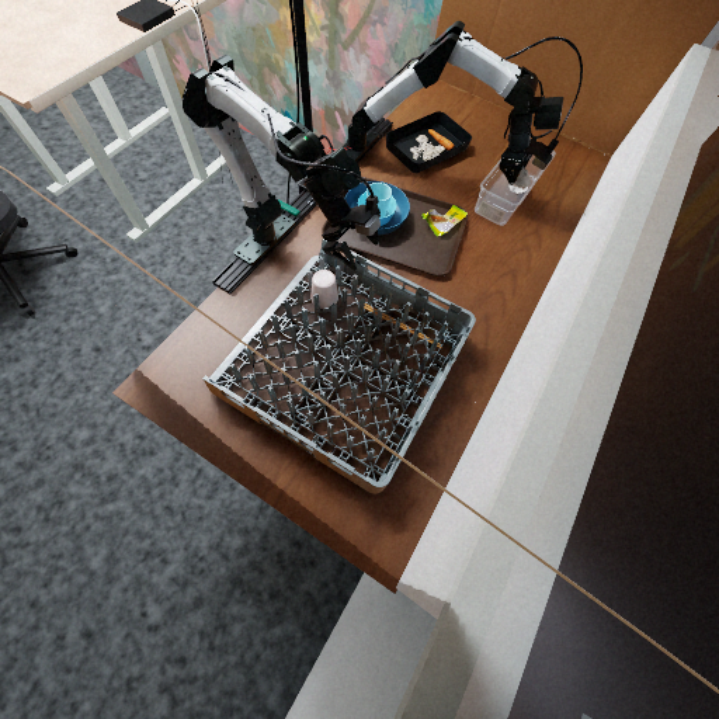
1. From the black tray at column 459, row 138, how far is the white cup at column 329, row 284? A rough figure will do. Reply in plain English.
The distance from the black tray at column 459, row 138 to the white cup at column 329, row 284 is 3 ft.
2. Distance from camera: which is greater, the grey dishwasher rack at column 450, row 316 or the black tray at column 459, row 138? Reply in plain English.
Of the two, the grey dishwasher rack at column 450, row 316 and the black tray at column 459, row 138, the farther is the black tray.
3. Is the distance from the camera to the white cup at column 329, row 284 greater than the distance to the crumpled snack wrapper at column 447, row 221? Answer yes or no.
no
4. Going by depth from the camera, is the spot at column 587, row 360 the nearer one relative to the spot at column 323, row 641? Answer yes or no.
yes
